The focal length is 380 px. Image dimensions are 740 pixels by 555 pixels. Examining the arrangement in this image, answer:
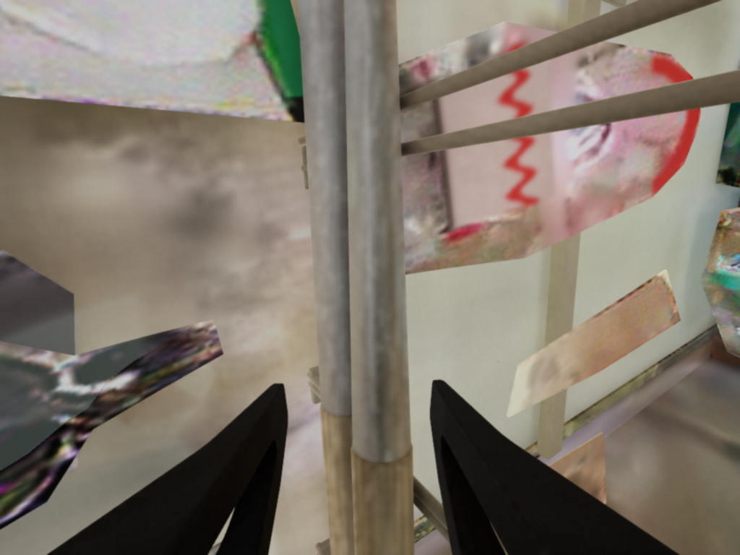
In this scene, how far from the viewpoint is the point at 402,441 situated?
13.2 centimetres

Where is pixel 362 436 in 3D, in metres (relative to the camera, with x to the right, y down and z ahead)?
(-0.003, 0.056, 0.131)

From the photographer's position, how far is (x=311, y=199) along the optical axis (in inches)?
5.51

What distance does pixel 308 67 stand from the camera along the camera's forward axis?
0.426 feet

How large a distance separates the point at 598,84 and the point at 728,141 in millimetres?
669

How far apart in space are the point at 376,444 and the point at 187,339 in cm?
7.1

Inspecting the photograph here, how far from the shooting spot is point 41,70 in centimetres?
10.5

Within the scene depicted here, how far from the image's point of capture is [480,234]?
0.18m

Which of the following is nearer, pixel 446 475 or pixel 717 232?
pixel 446 475

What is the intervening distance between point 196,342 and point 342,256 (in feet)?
0.19

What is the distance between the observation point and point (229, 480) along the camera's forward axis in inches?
2.58

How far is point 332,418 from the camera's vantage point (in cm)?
15.2

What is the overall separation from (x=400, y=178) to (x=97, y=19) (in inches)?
3.96

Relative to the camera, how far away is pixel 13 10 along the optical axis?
3.94 inches

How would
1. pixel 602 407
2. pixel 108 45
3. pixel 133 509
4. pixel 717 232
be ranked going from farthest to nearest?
pixel 717 232, pixel 602 407, pixel 108 45, pixel 133 509

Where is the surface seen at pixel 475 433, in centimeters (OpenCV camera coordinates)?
(2.1, 3.1, 7.5)

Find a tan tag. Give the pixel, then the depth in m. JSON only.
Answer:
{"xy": [657, 313], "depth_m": 0.250}

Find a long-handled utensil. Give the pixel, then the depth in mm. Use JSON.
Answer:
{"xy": [369, 115], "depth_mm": 116}

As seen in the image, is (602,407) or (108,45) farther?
(602,407)
